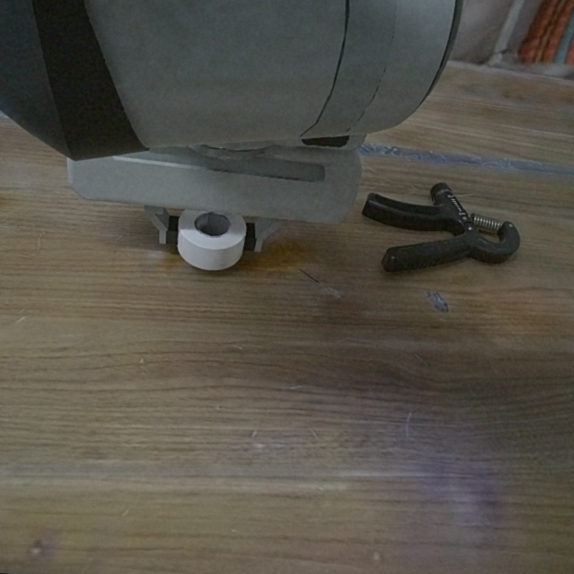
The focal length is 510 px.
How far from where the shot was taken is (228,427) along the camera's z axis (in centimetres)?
33.1

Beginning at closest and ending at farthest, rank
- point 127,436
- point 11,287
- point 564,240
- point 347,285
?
point 127,436 < point 11,287 < point 347,285 < point 564,240

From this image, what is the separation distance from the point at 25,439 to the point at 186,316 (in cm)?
13.2

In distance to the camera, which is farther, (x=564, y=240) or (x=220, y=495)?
(x=564, y=240)

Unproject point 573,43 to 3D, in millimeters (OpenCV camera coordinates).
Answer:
(446, -379, 788)

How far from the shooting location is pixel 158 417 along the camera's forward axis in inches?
12.85

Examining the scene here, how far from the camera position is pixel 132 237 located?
42.0 centimetres

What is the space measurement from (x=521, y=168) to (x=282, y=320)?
0.39m

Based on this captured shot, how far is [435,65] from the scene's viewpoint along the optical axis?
0.19 metres

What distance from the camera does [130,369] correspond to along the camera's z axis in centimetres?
34.4

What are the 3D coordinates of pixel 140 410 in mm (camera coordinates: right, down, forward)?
(-95, 80, 327)

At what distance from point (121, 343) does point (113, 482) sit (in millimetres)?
97

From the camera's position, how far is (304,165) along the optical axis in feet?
1.14

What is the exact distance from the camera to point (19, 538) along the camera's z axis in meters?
0.27

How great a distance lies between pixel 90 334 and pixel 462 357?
28.3 centimetres

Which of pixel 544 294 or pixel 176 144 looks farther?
pixel 544 294

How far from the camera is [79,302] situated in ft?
1.22
